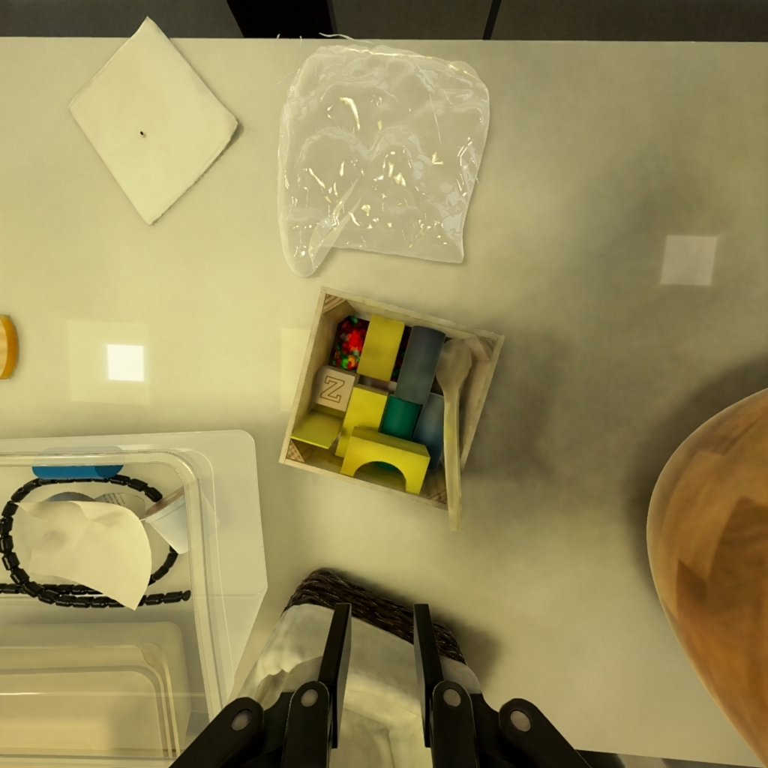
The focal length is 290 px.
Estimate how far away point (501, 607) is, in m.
0.28
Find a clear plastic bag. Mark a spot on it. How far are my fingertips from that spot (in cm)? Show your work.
Where the fingertips would meet: at (381, 624), depth ≈ 13.3 cm
Clear plastic bag: at (342, 184), depth ≈ 22.2 cm
Ahead = object depth - fingertip depth = 22.2 - 13.3 = 8.9 cm
Right of the fingertips ≈ -3.1 cm
Down from the fingertips ≈ -26.7 cm
Straight-line distance = √(ahead² + right² + down²) = √(8.9² + (-3.1)² + (-26.7)²) = 28.3 cm
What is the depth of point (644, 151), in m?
0.24
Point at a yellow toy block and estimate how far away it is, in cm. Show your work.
Position in the image: (367, 397)
Edge pixels: (345, 419), (378, 428)
Apparent span = √((378 - 345)² + (428 - 419)²) = 34 px
True span ≈ 2.9 cm
Distance = focal length · true span / apparent span = 290 · 2.9 / 34 = 24.7 cm
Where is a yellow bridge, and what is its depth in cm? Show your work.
Position in the image: (370, 445)
Edge pixels: (346, 449), (425, 471)
Apparent span = √((425 - 346)² + (471 - 449)²) = 82 px
True span ≈ 6.0 cm
Distance = focal length · true span / apparent span = 290 · 6.0 / 82 = 21.2 cm
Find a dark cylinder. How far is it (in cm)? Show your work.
Position in the image: (429, 343)
Edge pixels: (409, 401), (430, 327)
Apparent span = √((430 - 409)² + (401 - 327)²) = 77 px
True span ≈ 6.0 cm
Distance = focal length · true span / apparent span = 290 · 6.0 / 77 = 22.6 cm
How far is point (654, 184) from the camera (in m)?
0.24
